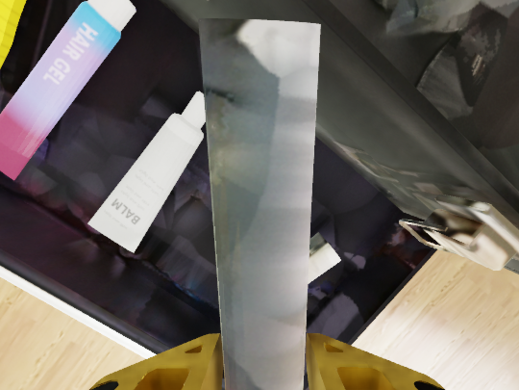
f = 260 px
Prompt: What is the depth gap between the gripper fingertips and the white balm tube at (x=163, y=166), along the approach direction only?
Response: 4.6 in

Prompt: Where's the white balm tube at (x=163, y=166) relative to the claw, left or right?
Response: left

